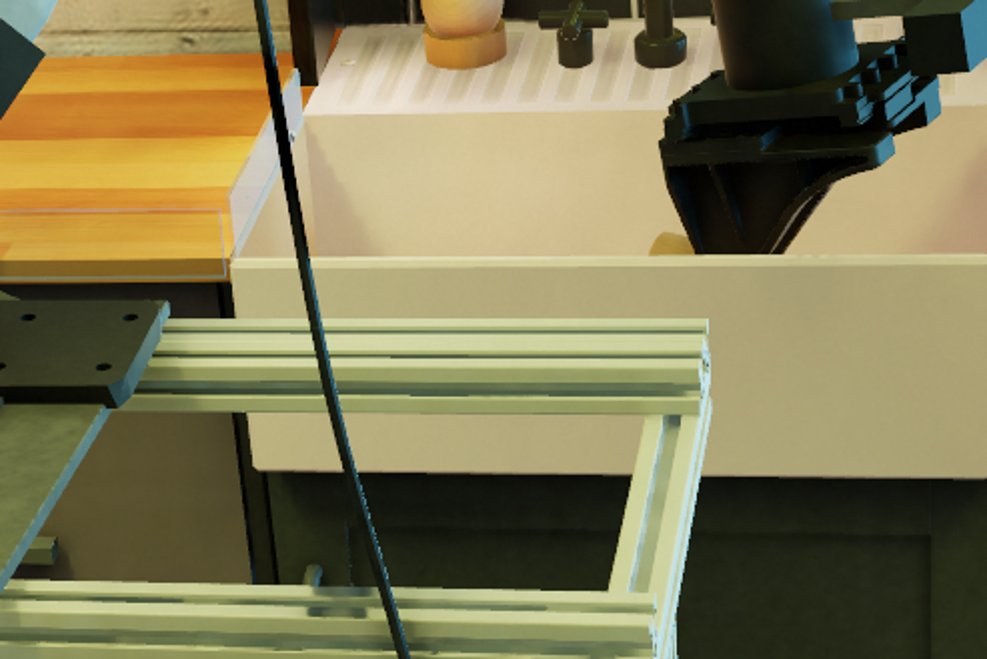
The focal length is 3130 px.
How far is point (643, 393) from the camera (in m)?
1.135
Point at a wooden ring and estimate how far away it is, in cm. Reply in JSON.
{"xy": [471, 49], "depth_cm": 155.5}
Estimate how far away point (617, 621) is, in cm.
97.4
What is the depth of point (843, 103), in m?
1.305
